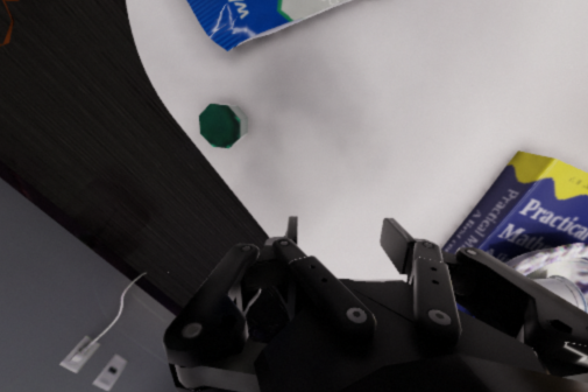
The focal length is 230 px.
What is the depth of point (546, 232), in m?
0.247
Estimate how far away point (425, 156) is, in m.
0.259
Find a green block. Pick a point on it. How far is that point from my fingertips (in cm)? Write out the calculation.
Where the fingertips would meet: at (339, 226), depth ~ 16.9 cm
Green block: at (220, 121), depth ~ 20.7 cm
Forward = object depth - fingertip depth = 20.7 - 16.9 = 3.8 cm
Right of the fingertips ~ -9.9 cm
Down from the fingertips ~ -9.1 cm
Total distance = sqrt(forward**2 + right**2 + down**2) = sqrt(3.8**2 + (-9.9)**2 + (-9.1)**2) = 14.0 cm
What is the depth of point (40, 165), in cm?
100.8
